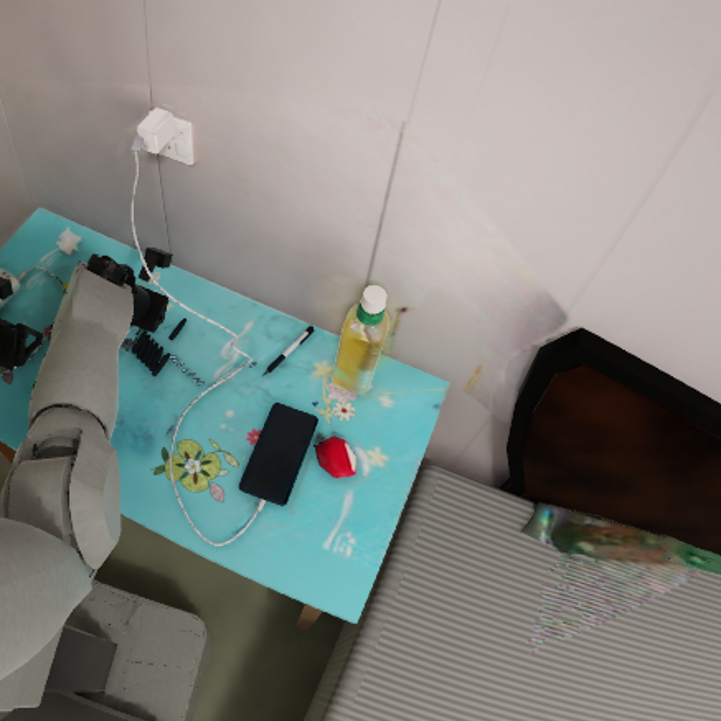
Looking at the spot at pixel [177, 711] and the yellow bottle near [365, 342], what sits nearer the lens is the yellow bottle near [365, 342].
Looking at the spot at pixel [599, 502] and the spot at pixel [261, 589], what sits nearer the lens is the spot at pixel [599, 502].
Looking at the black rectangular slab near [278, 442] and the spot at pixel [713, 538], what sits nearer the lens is the black rectangular slab near [278, 442].
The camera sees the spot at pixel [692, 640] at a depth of 1.128 metres.
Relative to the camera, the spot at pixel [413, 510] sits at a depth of 1.226 metres.
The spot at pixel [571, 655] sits 1.094 metres from the camera.
